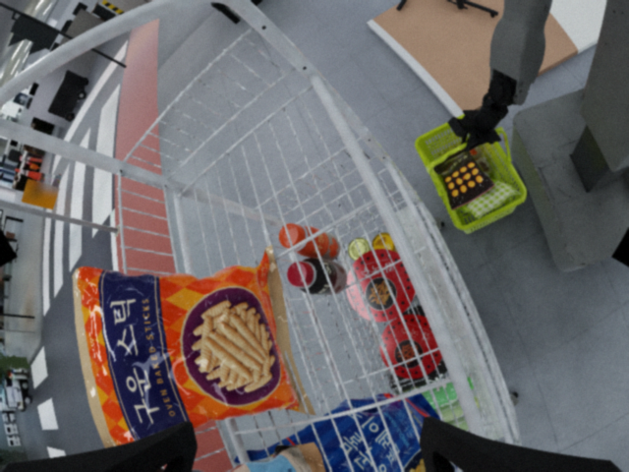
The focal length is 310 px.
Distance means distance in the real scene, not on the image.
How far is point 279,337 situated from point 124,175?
283 mm

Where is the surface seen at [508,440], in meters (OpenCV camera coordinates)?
(0.309, 0.325, 0.358)

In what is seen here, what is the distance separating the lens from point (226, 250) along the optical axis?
1616 millimetres

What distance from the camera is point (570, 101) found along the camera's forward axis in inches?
26.70

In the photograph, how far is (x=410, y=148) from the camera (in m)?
1.20

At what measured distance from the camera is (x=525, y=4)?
15.05 inches

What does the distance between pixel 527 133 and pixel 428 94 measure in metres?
0.55

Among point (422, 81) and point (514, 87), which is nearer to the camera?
point (514, 87)

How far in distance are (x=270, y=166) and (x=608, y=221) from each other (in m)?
1.45

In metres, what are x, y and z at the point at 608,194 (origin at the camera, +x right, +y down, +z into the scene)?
(0.824, -0.117, 0.599)

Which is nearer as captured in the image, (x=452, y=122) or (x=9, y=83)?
(x=9, y=83)

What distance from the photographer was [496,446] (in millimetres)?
60

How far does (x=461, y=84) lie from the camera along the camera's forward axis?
109.2cm

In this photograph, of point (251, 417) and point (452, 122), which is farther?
point (251, 417)

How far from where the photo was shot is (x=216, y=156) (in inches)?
71.27

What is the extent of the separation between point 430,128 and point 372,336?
86.7 centimetres

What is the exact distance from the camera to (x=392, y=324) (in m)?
0.57
